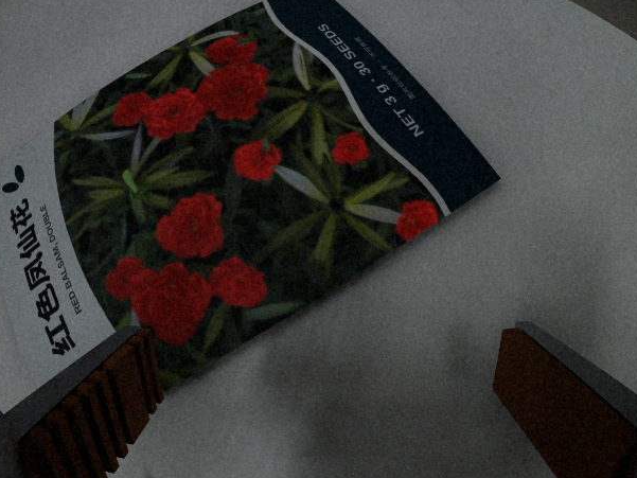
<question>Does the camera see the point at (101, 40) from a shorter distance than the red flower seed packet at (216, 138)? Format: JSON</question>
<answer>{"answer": false}</answer>
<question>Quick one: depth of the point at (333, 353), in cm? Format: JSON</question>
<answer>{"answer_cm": 10.6}</answer>
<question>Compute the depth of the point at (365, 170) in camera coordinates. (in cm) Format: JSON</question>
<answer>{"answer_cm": 11.7}</answer>
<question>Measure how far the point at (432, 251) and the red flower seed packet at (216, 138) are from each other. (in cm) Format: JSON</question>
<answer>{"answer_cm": 7.9}</answer>
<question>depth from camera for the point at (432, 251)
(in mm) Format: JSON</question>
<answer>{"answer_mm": 115}</answer>
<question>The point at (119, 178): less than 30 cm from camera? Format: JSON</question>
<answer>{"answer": true}</answer>
